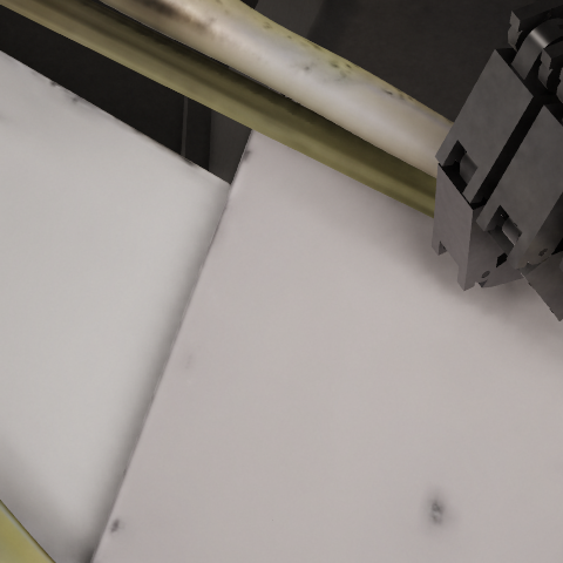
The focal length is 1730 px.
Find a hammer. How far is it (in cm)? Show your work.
Location: (400, 134)
Endpoints: (269, 86), (296, 34)
Size in pixels = √((296 − 269)² + (86 − 34)²) = 59 px
True size ≈ 2.5 cm
Distance from the camera = focal length × true size ÷ size in pixels = 1730 × 2.5 ÷ 59 = 73.3 cm
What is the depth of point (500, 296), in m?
0.724
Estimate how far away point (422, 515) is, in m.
0.654
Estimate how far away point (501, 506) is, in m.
0.668
